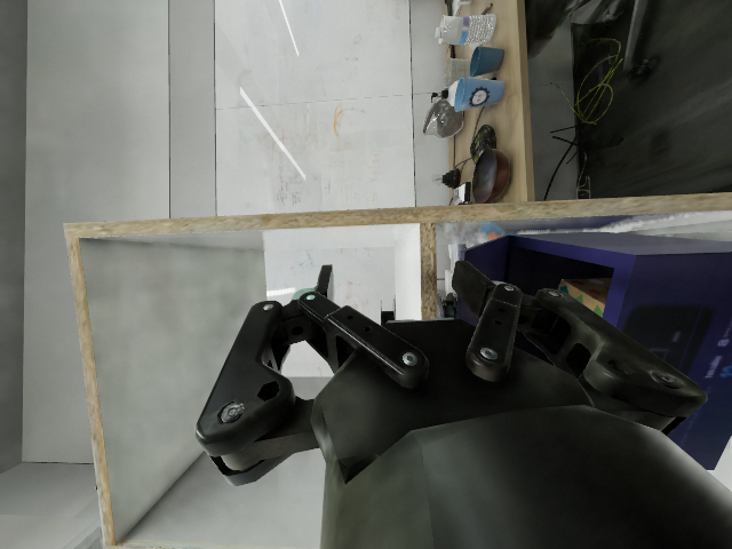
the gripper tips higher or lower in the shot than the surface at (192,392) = higher
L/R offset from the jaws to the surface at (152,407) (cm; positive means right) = -25.3
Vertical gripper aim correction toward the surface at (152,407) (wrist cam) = down
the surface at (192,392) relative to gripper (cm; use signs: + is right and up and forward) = [-24.7, -20.3, +5.2]
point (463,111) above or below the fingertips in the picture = above
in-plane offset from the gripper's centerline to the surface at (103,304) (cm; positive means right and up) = [-25.8, -4.6]
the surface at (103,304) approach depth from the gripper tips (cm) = 3.3
